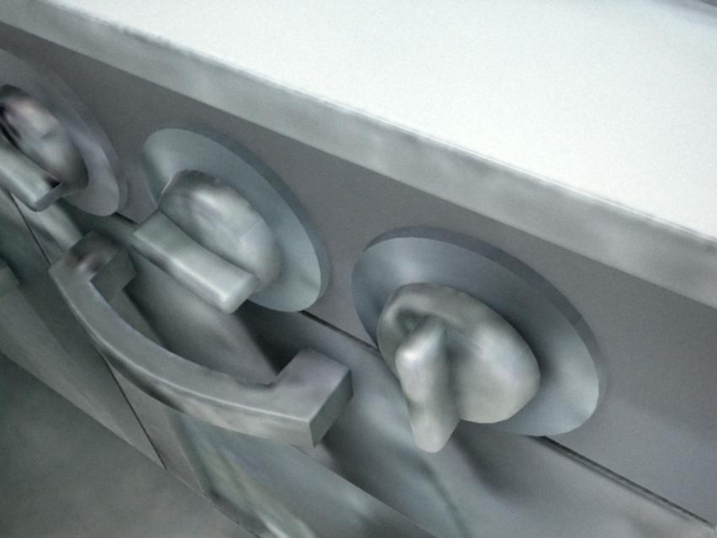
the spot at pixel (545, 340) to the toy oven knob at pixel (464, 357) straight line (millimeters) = 16
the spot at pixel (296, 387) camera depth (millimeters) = 199
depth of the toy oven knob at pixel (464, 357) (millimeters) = 140
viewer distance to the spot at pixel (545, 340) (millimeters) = 136
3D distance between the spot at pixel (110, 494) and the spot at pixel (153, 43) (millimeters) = 489
